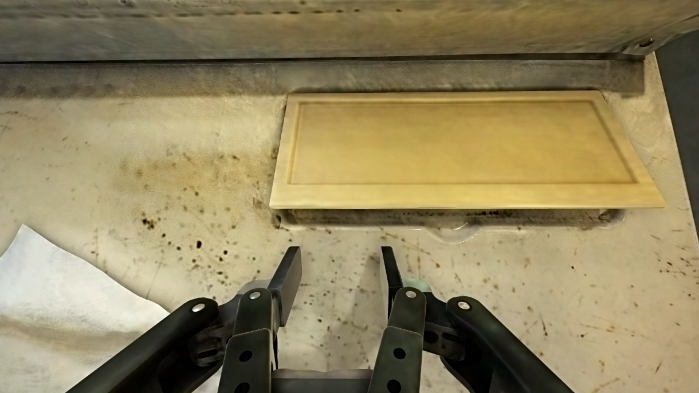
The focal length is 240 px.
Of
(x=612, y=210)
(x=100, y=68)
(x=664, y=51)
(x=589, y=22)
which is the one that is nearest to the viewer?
(x=589, y=22)

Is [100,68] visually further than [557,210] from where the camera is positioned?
Yes

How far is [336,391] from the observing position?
6.3 centimetres

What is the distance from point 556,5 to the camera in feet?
0.383

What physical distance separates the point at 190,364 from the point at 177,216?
0.337 ft

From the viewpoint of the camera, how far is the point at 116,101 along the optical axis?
0.179 m

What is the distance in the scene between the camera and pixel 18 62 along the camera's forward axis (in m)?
0.185

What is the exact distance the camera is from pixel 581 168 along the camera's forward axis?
13.8 centimetres

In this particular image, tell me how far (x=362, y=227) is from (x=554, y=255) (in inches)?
4.87

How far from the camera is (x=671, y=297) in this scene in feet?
0.466

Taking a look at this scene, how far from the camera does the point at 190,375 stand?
0.290 ft

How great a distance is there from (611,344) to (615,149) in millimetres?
119

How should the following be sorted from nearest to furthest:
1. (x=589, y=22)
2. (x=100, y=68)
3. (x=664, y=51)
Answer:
(x=589, y=22) < (x=100, y=68) < (x=664, y=51)

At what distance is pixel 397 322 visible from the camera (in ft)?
0.263

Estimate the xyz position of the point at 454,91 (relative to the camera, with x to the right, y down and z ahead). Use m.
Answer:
(0.075, -0.074, 0.167)

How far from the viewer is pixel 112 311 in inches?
5.33

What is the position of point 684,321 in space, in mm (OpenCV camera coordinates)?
(204, 76, 140)

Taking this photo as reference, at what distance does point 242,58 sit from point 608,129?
0.835ft

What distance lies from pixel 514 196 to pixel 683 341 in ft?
0.456

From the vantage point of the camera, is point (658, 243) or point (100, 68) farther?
point (100, 68)

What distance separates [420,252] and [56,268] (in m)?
0.215

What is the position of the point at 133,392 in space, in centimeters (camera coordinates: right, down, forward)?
(-5.9, 5.4, 6.8)

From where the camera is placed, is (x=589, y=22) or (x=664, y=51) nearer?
(x=589, y=22)
